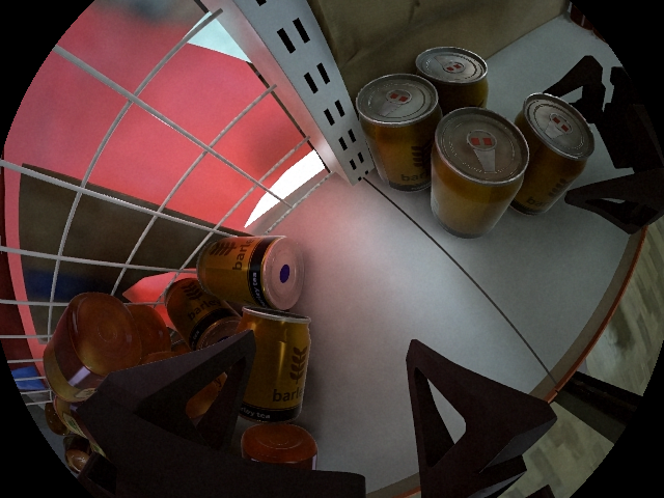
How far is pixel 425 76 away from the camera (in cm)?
13.7

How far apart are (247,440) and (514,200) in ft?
1.006

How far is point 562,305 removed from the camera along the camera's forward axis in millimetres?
133

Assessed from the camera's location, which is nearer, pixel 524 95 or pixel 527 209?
pixel 527 209

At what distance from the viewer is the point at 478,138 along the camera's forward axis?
0.114 metres

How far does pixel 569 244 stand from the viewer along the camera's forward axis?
14.1 centimetres

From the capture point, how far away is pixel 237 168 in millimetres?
162

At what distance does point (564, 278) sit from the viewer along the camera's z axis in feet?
0.451

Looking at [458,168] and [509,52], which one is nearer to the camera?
[458,168]

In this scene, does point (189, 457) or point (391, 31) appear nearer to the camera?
point (189, 457)

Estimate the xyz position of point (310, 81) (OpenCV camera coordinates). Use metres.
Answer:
(-0.013, -0.099, 0.115)

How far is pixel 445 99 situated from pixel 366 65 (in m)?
0.066

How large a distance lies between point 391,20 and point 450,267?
190 millimetres

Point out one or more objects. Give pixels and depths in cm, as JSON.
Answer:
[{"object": "pear tea bottle", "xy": [100, 325], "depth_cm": 10.6}, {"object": "gold can", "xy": [252, 272], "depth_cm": 17.6}, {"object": "white wire grid panel", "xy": [188, 37], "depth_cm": 6.6}]

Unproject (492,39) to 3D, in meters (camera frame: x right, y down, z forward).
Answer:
(0.199, -0.260, 0.162)

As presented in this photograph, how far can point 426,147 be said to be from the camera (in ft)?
0.501

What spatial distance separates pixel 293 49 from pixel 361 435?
289 mm

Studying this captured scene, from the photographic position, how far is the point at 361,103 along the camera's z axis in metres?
0.154
